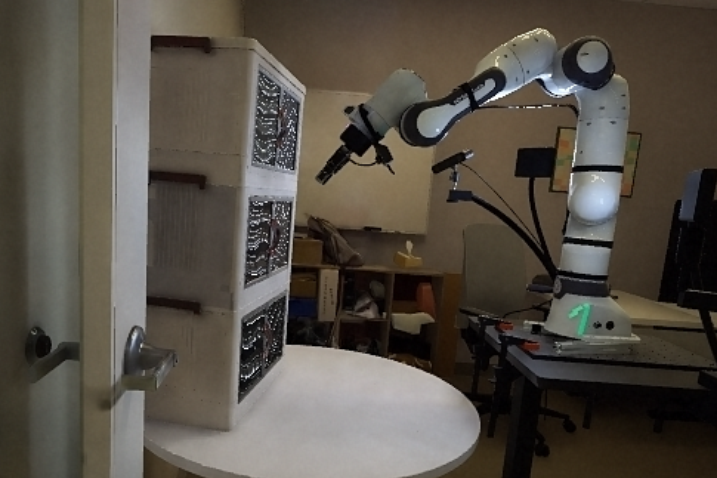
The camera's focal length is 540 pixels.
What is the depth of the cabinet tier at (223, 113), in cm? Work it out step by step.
Actual span ≈ 26.5 cm
Edges: (218, 184), (229, 48)
Span in pixels = √((229 - 218)² + (184 - 48)²) = 136 px
Depth = focal length × actual span / span in pixels = 540 × 26.5 / 136 = 105.2 cm
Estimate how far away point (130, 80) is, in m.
0.744
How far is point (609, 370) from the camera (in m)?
1.214
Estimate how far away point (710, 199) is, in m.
0.917
